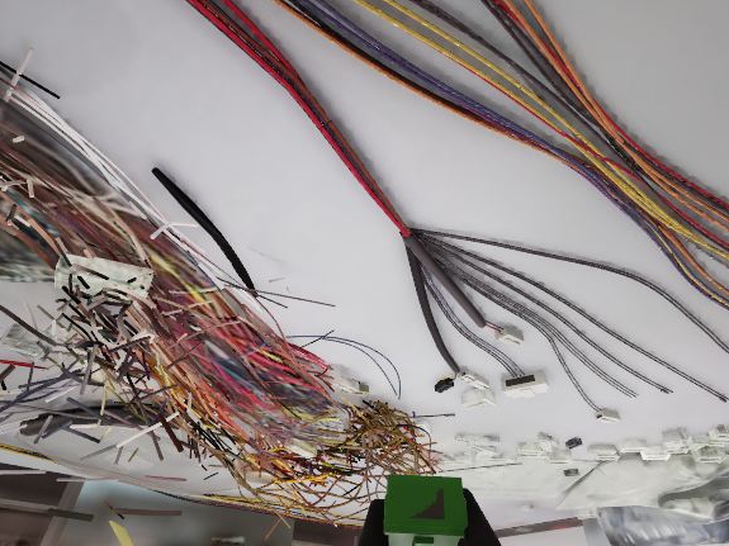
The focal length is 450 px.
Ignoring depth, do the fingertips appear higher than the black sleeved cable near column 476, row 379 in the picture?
no

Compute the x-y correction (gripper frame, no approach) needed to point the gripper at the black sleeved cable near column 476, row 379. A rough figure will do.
right 7 cm; down 16 cm

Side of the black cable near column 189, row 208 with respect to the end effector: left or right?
left

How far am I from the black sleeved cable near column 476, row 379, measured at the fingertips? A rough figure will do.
about 27 cm

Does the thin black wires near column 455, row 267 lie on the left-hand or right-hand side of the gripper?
right

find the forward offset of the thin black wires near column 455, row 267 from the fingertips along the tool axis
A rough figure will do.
about 16 cm

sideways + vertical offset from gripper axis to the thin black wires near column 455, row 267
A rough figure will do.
right 3 cm; down 3 cm

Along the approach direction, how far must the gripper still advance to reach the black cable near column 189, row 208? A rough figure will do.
about 14 cm

